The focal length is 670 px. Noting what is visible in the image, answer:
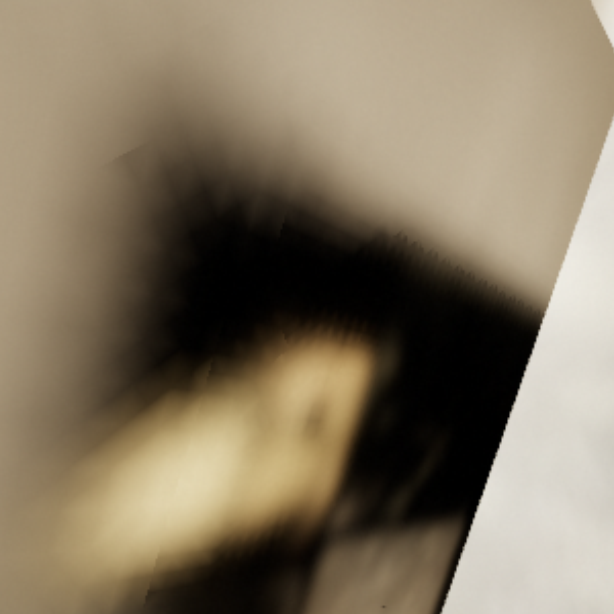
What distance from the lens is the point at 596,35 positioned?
8.206 ft

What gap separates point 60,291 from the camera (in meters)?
1.044

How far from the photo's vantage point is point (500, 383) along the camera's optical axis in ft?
8.662

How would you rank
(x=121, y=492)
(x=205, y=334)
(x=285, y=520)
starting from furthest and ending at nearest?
(x=285, y=520)
(x=205, y=334)
(x=121, y=492)

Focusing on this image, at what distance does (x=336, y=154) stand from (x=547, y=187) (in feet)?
4.058

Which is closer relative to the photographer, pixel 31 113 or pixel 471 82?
pixel 31 113

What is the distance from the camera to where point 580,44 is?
2412 millimetres

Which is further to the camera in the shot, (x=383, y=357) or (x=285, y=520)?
(x=383, y=357)

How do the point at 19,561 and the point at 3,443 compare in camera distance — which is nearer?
the point at 3,443

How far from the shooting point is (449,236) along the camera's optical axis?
6.658ft

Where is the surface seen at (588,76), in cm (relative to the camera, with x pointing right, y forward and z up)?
(94.3, 253.7, 76.6)

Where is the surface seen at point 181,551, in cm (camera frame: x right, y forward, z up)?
(-27.4, 140.4, -53.7)

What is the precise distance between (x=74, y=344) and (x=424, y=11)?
1.135 metres

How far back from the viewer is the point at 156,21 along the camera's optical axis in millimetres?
1096

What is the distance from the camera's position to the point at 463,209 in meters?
2.059

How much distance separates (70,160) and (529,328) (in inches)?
83.21

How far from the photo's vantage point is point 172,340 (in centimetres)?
125.8

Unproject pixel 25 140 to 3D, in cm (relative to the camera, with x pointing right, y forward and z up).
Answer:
(-40.2, 95.5, 23.7)

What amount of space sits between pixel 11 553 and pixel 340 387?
0.942 meters

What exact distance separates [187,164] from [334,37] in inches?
17.94

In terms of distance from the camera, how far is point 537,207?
8.141ft

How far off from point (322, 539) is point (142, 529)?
722 millimetres

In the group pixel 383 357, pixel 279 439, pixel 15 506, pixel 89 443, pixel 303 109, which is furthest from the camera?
pixel 383 357
